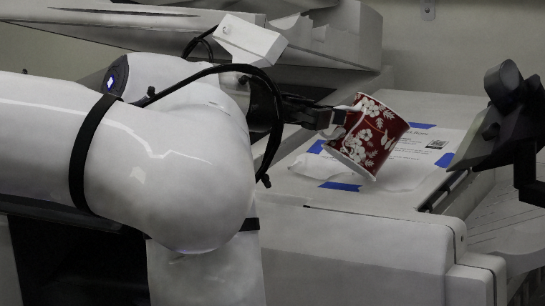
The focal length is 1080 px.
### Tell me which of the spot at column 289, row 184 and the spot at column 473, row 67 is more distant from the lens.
The spot at column 473, row 67

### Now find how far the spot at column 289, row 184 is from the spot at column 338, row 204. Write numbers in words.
Eleven centimetres

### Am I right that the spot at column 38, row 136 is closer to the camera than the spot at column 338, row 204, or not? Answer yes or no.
Yes

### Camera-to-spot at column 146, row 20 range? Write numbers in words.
One hundred seventy-four centimetres

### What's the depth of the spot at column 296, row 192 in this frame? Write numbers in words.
One hundred fifty-eight centimetres

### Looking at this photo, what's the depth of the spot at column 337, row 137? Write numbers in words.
One hundred fifty-one centimetres

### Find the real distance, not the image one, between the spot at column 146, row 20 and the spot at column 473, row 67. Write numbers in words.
Seventy-one centimetres

